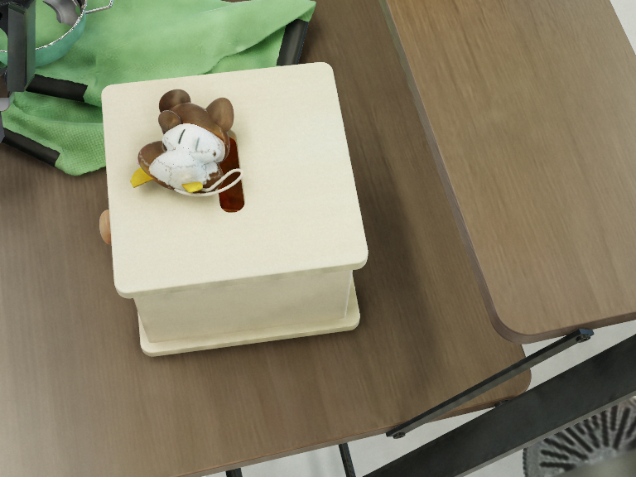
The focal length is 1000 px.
Q1. Give the depth of the spot at [135, 200] relative to the camera.
A: 605 mm B: 1057 mm
A1. A

Q2. Quick one: depth of the steel pot at [42, 55]?
A: 538 mm B: 759 mm
A2. B

Q3. Which lies at a shorter distance from the camera: the spot at [79, 164] or the spot at [604, 154]?
A: the spot at [79, 164] B: the spot at [604, 154]
A3. B

Q4. Give me the difference in range between the spot at [92, 110] and the spot at [39, 470], the first being farther.
A: 257 mm B: 120 mm
A4. B

Q5. Does the gap between the lens and the spot at [74, 323] exceed 310 mm?
A: Yes B: No
A5. A

